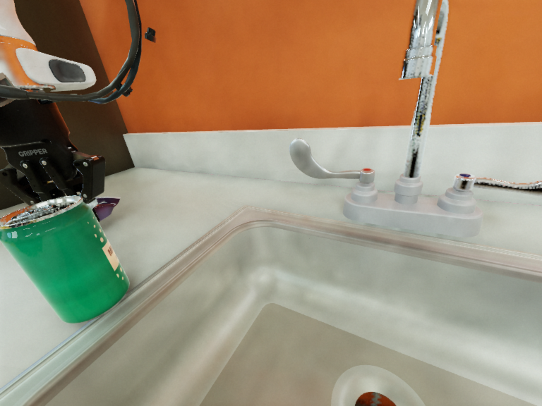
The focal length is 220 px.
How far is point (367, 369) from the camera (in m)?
0.247
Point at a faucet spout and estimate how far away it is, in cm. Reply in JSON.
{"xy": [422, 37], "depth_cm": 15.5}
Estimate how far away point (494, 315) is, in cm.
23.2
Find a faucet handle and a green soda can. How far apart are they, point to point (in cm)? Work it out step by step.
Faucet handle: pixel (309, 169), depth ≈ 31.8 cm
Green soda can: pixel (58, 269), depth ≈ 17.3 cm
Difference across the image ≈ 24.0 cm
Depth difference = 31.8 - 17.3 = 14.5 cm
Straight-line distance = √(difference across the image² + depth difference²) = √(24.0² + 14.5²) = 28.0 cm
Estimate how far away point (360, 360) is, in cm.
25.5
